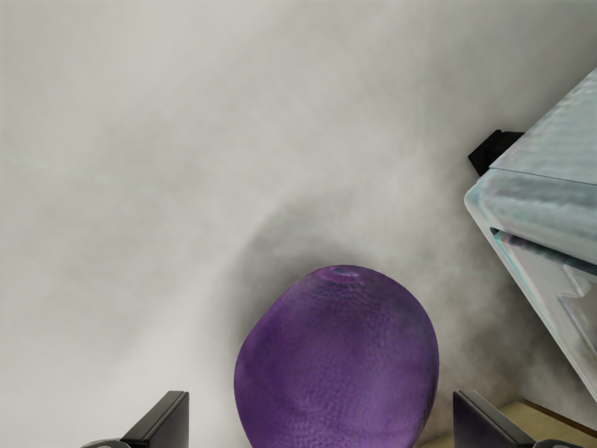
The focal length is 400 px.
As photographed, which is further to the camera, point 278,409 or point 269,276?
point 269,276

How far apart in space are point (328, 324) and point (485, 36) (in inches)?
5.40

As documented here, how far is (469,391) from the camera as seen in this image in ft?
0.42

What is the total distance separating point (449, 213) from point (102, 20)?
0.518 feet

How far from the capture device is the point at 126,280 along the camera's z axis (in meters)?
0.16

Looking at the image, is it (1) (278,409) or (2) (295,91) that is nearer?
(1) (278,409)

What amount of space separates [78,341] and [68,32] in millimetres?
112

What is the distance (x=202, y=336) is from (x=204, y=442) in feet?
0.18

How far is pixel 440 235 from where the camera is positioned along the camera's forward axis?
0.623 feet

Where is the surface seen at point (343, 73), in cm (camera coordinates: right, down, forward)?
(1.8, -5.9, 15.9)

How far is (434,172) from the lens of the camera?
0.592 feet

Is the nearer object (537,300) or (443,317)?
(537,300)

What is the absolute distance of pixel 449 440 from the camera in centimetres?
21.9

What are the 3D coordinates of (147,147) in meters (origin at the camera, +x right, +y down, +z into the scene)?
(-0.055, -0.028, 0.147)

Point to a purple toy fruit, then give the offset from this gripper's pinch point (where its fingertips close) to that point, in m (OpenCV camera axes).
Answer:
(318,391), offset (-0.001, -0.013, -0.017)

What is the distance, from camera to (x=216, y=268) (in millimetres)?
166

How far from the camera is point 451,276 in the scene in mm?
198

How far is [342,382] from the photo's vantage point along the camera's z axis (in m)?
0.13
